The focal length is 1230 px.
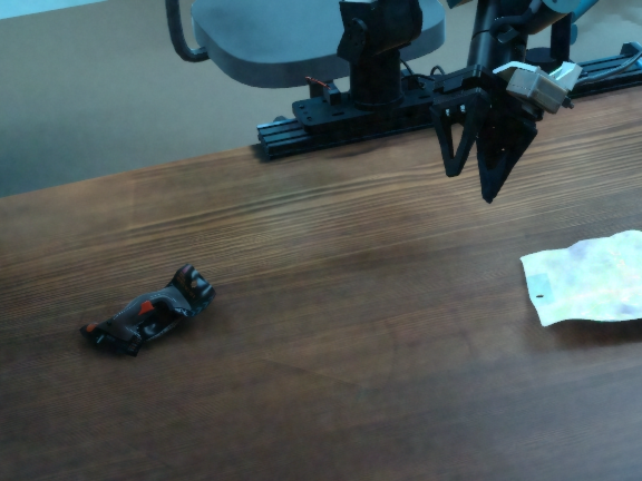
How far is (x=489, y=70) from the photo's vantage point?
1.190 meters

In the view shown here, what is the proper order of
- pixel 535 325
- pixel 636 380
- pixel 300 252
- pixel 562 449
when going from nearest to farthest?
pixel 562 449, pixel 636 380, pixel 535 325, pixel 300 252

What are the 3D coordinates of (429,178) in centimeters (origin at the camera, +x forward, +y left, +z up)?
(139.8, -12.4, 7.1)

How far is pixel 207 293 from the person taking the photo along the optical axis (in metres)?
1.185

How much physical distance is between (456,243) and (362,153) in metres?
0.229

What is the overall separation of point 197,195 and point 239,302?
0.225 m

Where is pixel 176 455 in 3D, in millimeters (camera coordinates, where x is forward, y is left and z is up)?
(1034, 121, -181)

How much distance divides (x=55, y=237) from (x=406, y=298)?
40.6 cm

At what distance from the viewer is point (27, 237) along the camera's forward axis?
135.1 cm

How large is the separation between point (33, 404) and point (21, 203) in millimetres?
375

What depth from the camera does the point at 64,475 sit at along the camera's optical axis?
102.3 cm

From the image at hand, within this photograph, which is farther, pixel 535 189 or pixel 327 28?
pixel 327 28

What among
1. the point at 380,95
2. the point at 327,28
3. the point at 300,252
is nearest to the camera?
the point at 300,252

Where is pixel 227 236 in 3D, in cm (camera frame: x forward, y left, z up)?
(132.3, 10.0, 0.4)

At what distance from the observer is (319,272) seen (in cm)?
125.2

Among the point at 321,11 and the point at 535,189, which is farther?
the point at 321,11

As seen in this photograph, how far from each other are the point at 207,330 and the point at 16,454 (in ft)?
0.729

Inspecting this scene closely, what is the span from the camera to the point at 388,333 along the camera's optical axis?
45.53 inches

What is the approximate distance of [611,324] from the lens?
114.3 centimetres

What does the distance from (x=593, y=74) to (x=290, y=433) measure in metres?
0.734

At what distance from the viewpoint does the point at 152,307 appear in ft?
3.836

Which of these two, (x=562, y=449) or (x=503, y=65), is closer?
(x=562, y=449)

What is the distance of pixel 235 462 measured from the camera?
102.2cm
